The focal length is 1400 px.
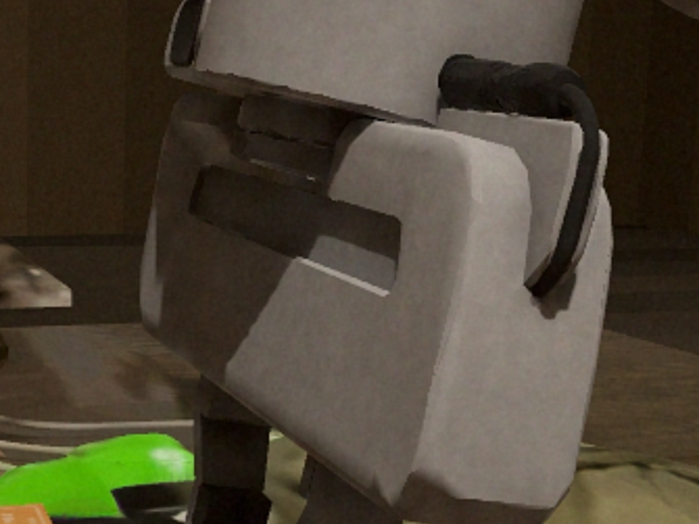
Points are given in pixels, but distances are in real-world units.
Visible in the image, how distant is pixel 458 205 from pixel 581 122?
0.03 meters

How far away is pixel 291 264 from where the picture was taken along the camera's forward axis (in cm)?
32.8

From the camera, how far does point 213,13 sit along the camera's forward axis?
33.2cm

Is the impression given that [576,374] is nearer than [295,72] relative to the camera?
Yes

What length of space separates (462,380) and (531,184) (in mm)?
40

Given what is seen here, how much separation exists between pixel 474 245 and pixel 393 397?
0.113 ft

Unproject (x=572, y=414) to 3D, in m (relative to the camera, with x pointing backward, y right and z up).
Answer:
(-0.265, 0.043, -0.029)

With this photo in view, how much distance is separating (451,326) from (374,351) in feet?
0.09

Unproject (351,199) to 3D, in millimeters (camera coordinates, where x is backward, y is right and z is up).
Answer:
(-304, 1, 13)

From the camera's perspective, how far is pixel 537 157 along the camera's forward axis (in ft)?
0.87

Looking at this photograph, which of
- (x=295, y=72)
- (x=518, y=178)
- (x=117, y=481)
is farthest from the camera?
(x=117, y=481)

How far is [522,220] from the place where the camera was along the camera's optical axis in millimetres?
261

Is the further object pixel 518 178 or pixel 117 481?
pixel 117 481

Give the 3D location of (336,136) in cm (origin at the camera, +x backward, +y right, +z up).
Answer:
(-31.8, -0.3, 2.8)

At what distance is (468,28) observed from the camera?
1.006 ft

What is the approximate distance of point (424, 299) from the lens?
26.4 centimetres

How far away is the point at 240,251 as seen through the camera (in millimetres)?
361

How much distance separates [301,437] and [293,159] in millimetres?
64

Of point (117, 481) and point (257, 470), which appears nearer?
point (257, 470)

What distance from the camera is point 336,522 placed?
1.012 feet

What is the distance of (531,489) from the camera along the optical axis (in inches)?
10.36

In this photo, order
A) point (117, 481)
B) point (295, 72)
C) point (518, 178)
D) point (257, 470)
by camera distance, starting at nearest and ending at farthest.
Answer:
point (518, 178) → point (295, 72) → point (257, 470) → point (117, 481)

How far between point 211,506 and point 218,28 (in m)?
0.13
